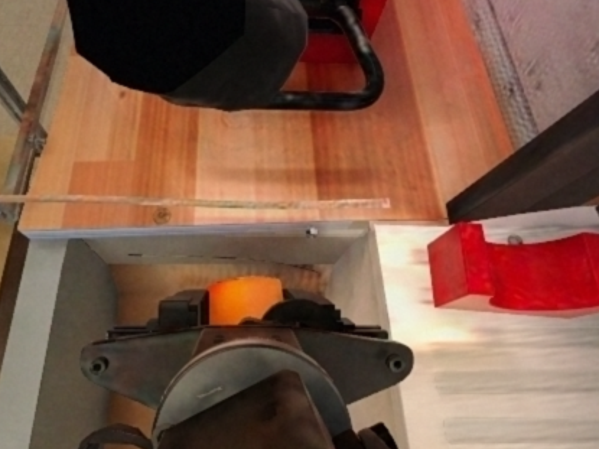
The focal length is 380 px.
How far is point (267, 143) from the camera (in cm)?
20.2
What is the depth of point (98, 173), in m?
0.191
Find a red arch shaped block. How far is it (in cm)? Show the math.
Pixel: (521, 277)
Endpoints: (517, 314), (523, 244)
Size in pixels = √((523 - 517)² + (314 - 244)²) = 70 px
Real size ≈ 3.2 cm
Depth = focal length × real size / size in pixels = 380 × 3.2 / 70 = 17.4 cm
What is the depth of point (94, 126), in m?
0.202
